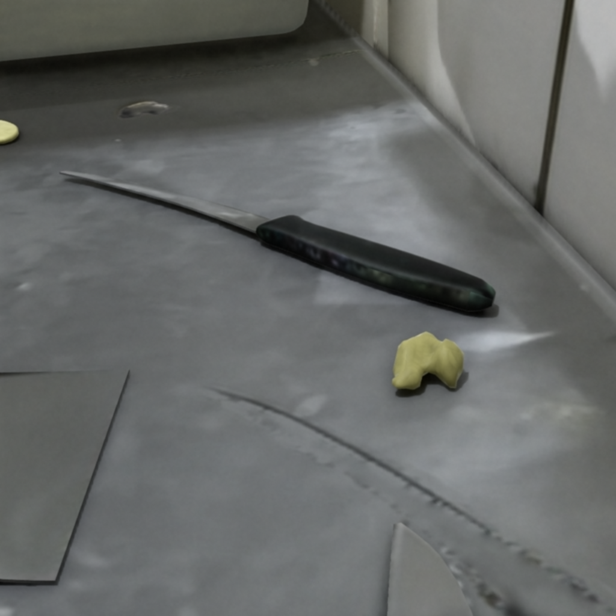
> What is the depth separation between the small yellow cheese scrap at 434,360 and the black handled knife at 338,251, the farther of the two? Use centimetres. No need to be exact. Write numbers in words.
Six centimetres
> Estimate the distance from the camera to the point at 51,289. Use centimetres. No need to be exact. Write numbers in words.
Thirty-eight centimetres
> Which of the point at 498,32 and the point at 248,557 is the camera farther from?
The point at 498,32
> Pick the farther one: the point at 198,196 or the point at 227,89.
The point at 227,89
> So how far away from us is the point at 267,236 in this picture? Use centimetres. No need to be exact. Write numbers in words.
Forty centimetres
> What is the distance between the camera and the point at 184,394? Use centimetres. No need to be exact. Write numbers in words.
Thirty-two centimetres
